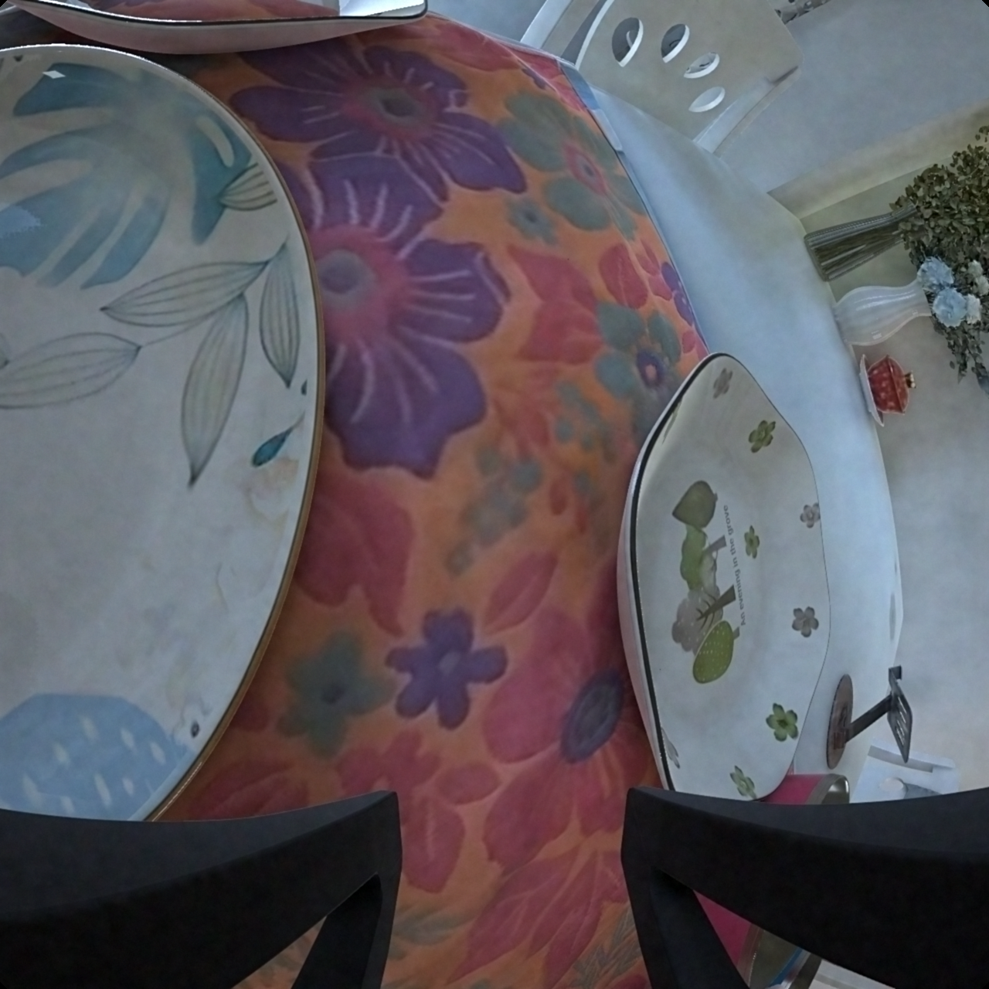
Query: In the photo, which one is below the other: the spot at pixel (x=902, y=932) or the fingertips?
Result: the spot at pixel (x=902, y=932)
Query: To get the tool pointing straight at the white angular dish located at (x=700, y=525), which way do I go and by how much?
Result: 3.6in to the right; 2.1in up
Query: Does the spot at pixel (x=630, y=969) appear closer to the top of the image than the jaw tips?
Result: no
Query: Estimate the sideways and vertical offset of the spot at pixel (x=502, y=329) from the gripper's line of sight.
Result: 0.0in to the left; 4.6in up
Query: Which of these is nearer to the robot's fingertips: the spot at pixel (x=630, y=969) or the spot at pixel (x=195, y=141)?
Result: the spot at pixel (x=195, y=141)
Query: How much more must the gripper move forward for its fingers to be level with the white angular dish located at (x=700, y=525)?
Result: 5.4in
